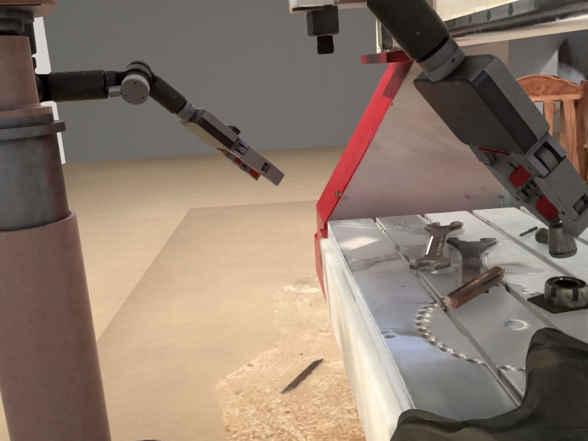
The straight-line distance between point x=39, y=204 and the open-end wrench at x=436, y=233 is 60.0 centimeters.
The scene depth at the reddish-brown bar at x=467, y=292 is 65.8 centimeters.
Along the camera's viewing axis, the collet nut at x=567, y=285 is 66.1 centimeters out.
When the dark flat wrench at x=469, y=264 and the open-end wrench at x=436, y=233 are compared by camera distance, the farther is the open-end wrench.
The camera's distance to the upright grey collet at x=567, y=248 comes out to 73.9 centimeters.
Point x=583, y=201 lies at roughly 69.6 centimeters from the camera.
Between point x=476, y=250 and the collet nut at x=567, y=285, the distance is 18.2 centimeters.
How much farther point x=476, y=250 is than point x=491, y=439 from the camera: 42.1 centimeters.
